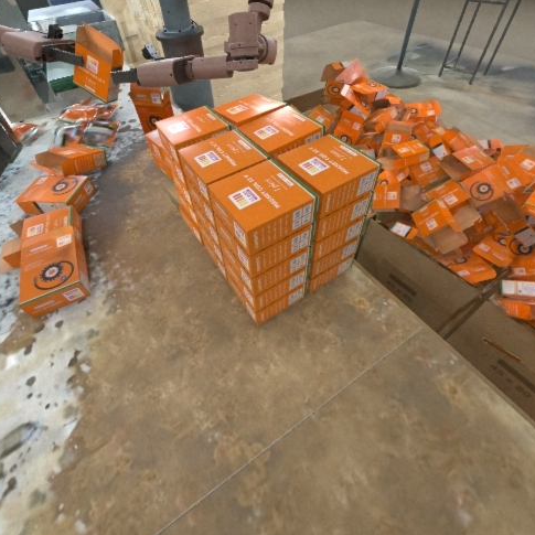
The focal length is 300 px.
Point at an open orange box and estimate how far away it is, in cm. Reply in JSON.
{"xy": [71, 216], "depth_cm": 68.7}
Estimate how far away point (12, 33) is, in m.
0.752
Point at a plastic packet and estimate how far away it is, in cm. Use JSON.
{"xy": [96, 131], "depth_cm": 97.0}
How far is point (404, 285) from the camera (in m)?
1.263
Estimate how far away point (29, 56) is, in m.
0.748
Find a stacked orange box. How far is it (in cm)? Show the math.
Position in the image: (253, 194)
Edges: (223, 223), (302, 182)
Size in the image = sqrt((302 - 223)^2 + (223 - 182)^2) = 89 px
Actual size ≈ 11.8 cm
Distance from the camera = focal length * actual size / size in the image = 300 * 11.8 / 89 = 39.8 cm
